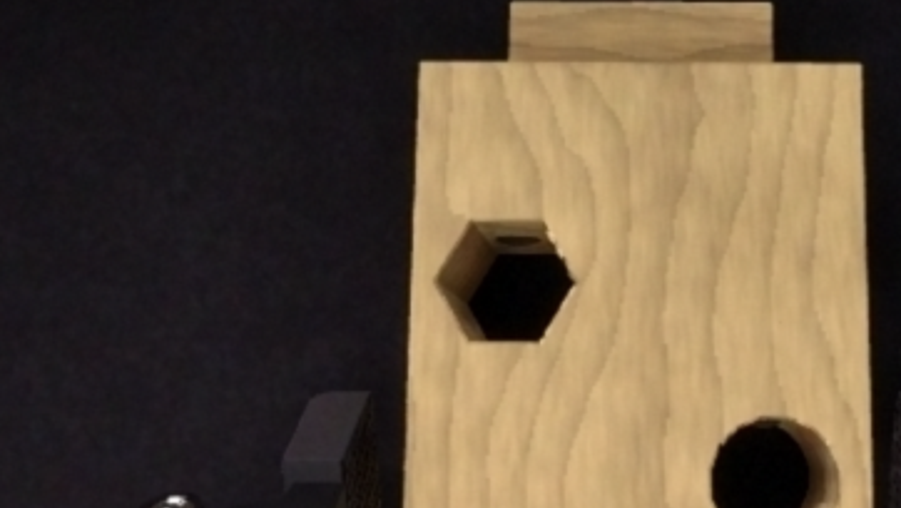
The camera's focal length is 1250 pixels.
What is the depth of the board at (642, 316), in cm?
15.9
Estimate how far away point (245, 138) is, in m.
0.193
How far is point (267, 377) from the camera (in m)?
0.187
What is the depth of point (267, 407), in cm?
18.6
